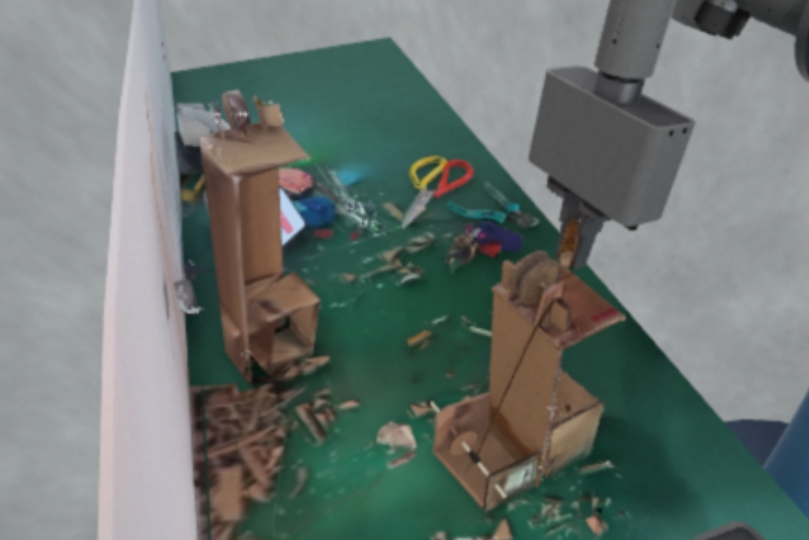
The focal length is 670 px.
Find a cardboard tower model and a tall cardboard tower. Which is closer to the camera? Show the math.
Cardboard tower model: at (527, 301), depth ≈ 61.4 cm
Tall cardboard tower: at (255, 210), depth ≈ 79.9 cm
Compare the depths: 61.4 < 79.9
Answer: cardboard tower model
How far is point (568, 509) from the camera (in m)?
0.716
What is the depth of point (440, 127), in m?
1.419
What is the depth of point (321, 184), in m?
1.250
